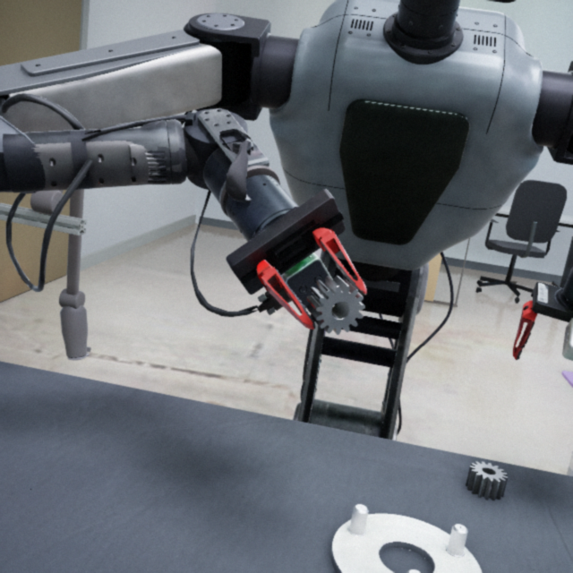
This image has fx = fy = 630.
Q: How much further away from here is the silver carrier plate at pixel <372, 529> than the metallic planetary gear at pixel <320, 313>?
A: ~11.0 cm.
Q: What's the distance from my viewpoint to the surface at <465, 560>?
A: ~58.8 cm.
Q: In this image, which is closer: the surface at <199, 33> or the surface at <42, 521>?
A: The surface at <42, 521>.
